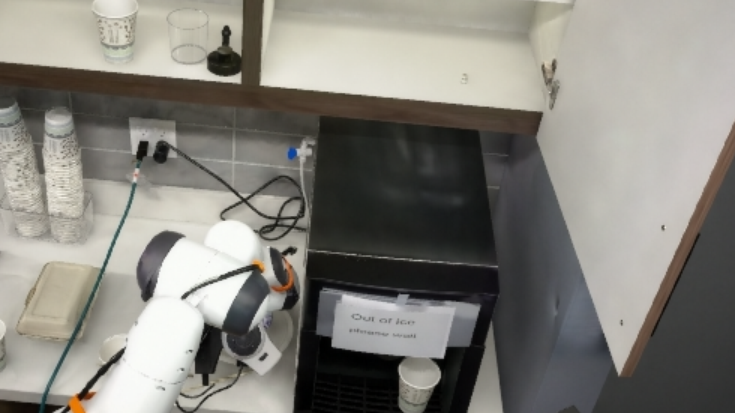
Operator: Give the true size of the clear glass at 185,26 along its longest axis.
Robot: 0.1 m
Operator: Exceeds 0.2 m in width: the clear glass at 185,26? True or false?
Robot: false
Operator: distance camera the clear glass at 185,26
Robot: 1.9 m
